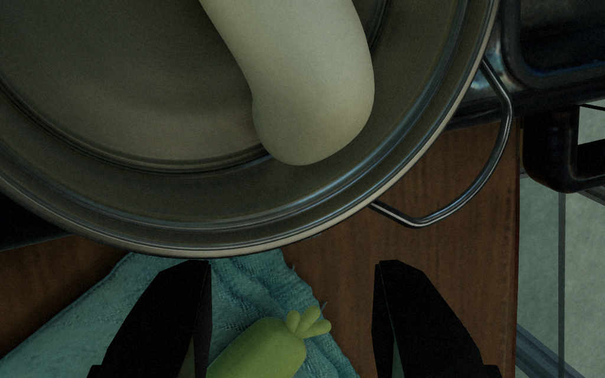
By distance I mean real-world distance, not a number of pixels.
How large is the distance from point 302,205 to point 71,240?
101mm

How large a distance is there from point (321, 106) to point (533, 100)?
0.324 ft

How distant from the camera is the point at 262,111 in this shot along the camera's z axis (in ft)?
0.386

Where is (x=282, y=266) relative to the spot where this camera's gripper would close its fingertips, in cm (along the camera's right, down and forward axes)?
(-0.4, -0.3, 4.6)

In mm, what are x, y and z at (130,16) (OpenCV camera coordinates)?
(-32, -32, 128)

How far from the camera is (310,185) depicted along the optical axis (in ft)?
0.426

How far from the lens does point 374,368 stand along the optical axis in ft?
0.840

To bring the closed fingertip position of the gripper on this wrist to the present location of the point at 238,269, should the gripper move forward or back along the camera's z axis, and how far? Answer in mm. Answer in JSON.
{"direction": "forward", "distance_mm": 39}

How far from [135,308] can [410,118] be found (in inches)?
2.88

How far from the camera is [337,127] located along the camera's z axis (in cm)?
11.1

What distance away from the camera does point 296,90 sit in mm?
108

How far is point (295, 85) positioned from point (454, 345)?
0.065 m

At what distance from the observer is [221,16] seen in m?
0.108

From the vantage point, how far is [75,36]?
126 millimetres

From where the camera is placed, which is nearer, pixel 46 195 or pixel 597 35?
pixel 46 195

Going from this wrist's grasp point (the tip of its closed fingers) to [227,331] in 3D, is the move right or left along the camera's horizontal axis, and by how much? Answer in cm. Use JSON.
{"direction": "left", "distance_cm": 2.2}

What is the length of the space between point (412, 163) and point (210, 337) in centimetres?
7.8

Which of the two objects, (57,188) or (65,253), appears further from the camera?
(65,253)

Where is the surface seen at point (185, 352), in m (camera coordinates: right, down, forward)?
(-0.023, 0.033, 0.137)

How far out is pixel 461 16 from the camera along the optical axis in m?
0.127

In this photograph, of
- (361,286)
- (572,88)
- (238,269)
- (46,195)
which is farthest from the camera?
(361,286)

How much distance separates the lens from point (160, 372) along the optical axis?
0.431ft

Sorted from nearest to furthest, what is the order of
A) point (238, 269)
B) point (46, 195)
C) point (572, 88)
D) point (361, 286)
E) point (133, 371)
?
point (46, 195), point (133, 371), point (572, 88), point (238, 269), point (361, 286)

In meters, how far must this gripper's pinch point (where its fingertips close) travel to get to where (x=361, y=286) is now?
0.069

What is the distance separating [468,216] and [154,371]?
0.148m

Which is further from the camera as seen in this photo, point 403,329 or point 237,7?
point 403,329

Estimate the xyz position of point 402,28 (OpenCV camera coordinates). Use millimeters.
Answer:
(21, -33, 142)
